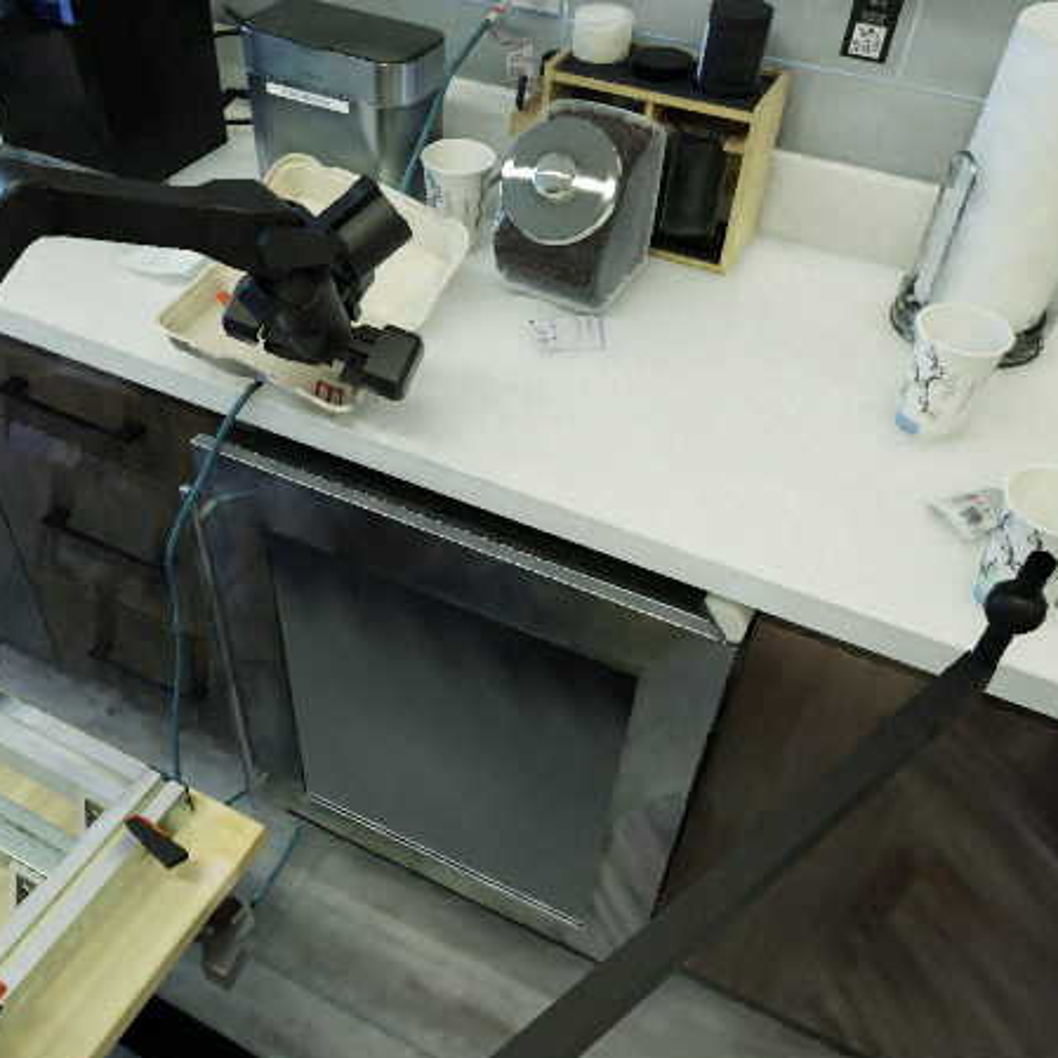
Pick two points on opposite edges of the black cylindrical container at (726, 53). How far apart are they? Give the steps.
Actual size ≈ 6.6 cm
Edges: (704, 44), (765, 52)
Size in the image = sqrt((765 - 704)^2 + (52 - 44)^2) = 62 px
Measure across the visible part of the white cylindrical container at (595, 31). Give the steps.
Actual size ≈ 6.6 cm
Edges: (575, 29), (631, 36)
Size in the image = sqrt((631 - 575)^2 + (36 - 29)^2) = 56 px
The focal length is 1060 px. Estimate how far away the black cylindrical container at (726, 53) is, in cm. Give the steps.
Distance = focal length * actual size / size in the image = 1060 * 6.6 / 62 = 112.8 cm
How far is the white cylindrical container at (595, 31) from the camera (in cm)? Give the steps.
Distance = focal length * actual size / size in the image = 1060 * 6.6 / 56 = 124.9 cm
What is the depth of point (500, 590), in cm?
105.1
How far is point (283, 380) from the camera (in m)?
1.094
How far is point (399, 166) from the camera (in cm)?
126.2
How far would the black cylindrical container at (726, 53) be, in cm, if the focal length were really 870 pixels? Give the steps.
Distance = focal length * actual size / size in the image = 870 * 6.6 / 62 = 92.6 cm
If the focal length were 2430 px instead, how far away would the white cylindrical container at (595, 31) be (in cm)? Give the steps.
Distance = focal length * actual size / size in the image = 2430 * 6.6 / 56 = 286.4 cm
